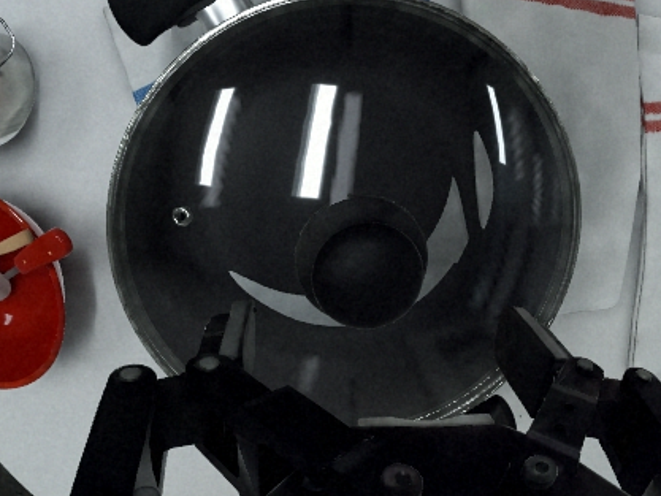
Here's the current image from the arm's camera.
### Find the depth of the red handled utensil at x=56, y=246.
(A) 12.4 cm
(B) 44.7 cm
(C) 23.5 cm
C

### Which one's further back, the spot at x=622, y=76 or the spot at x=365, y=458?
(A) the spot at x=622, y=76
(B) the spot at x=365, y=458
A

### What's the range from the camera to the spot at x=379, y=466?
(A) 3.6 cm
(B) 7.2 cm
(C) 14.6 cm
B

